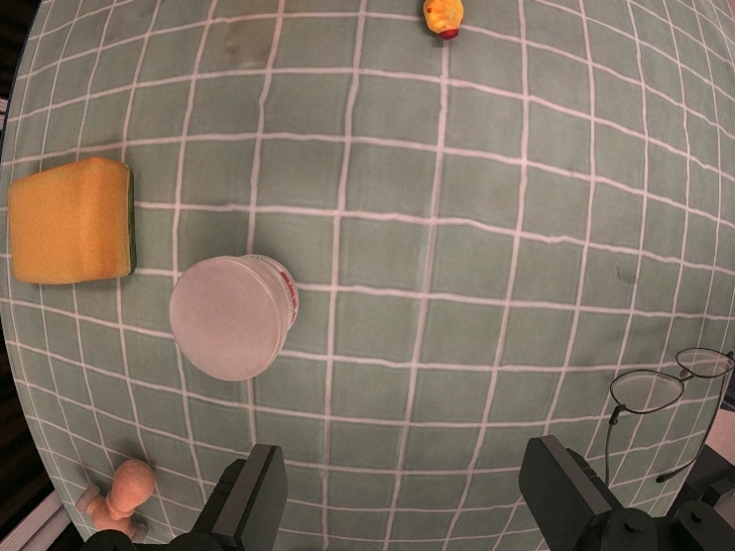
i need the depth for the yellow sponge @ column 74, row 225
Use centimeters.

About 13.7 centimeters.

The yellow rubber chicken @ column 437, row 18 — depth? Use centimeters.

About 14.3 centimeters.

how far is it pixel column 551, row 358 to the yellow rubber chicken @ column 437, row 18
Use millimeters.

About 205 millimeters.

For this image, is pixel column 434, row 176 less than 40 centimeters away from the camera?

Yes.

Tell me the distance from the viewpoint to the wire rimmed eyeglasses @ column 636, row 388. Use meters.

About 0.162 meters.

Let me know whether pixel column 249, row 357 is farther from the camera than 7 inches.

No.

